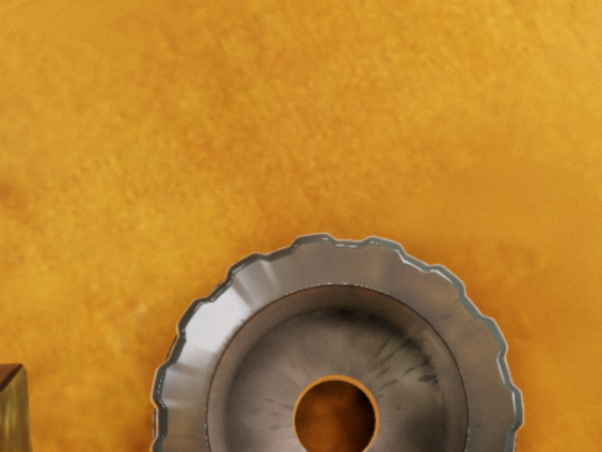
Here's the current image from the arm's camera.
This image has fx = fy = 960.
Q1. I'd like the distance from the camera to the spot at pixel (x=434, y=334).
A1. 15.1cm

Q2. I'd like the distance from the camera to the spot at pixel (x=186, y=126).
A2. 19.2cm

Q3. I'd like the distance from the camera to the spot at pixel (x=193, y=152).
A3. 19.1cm

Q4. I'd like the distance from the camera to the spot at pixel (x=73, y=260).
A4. 18.6cm

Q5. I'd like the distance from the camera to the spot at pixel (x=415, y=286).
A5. 15.1cm

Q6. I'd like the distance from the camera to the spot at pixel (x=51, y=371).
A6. 18.1cm

